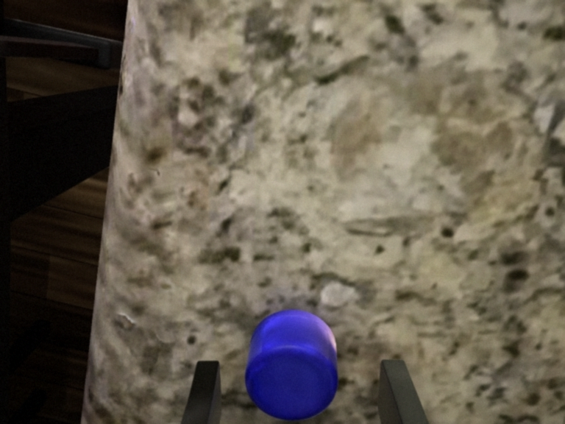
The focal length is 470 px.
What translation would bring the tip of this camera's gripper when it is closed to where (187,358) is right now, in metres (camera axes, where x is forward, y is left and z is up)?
(0.013, 0.041, 0.002)

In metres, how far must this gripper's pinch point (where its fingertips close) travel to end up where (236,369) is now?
0.027

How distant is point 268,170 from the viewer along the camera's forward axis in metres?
0.149

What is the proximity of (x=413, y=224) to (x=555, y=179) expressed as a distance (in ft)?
0.147

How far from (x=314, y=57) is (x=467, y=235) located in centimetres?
7.5

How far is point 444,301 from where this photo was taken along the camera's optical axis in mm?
160

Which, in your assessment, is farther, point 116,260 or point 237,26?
point 116,260

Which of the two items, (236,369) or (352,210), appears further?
(236,369)

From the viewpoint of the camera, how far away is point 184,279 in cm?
16.3

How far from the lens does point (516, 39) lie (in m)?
0.134

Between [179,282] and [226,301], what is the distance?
0.018 metres

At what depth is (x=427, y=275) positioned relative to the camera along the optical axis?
0.157m

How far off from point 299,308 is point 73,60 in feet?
0.614

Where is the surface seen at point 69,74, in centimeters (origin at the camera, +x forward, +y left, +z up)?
(104.8, 47.5, 30.6)

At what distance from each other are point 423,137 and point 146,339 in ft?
0.390

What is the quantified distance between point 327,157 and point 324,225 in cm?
2.2

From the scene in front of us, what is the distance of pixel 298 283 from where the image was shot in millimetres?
161

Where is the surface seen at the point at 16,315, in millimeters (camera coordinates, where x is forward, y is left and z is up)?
(1250, 708, -275)

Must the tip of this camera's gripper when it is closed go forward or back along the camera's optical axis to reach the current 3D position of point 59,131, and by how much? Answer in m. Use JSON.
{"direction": "forward", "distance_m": 0.216}

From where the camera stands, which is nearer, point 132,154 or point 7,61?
point 132,154

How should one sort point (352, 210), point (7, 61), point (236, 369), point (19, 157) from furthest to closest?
1. point (7, 61)
2. point (19, 157)
3. point (236, 369)
4. point (352, 210)

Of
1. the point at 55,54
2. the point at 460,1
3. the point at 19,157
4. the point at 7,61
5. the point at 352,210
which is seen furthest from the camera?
the point at 7,61

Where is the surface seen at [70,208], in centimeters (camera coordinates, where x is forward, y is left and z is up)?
(114.7, 51.7, 0.8)

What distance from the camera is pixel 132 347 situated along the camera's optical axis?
0.565ft

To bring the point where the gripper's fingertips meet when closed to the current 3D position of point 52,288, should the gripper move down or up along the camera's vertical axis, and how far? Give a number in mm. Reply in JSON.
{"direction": "down", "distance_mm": 141}

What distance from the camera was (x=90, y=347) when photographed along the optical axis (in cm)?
17.9

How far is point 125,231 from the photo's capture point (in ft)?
0.519
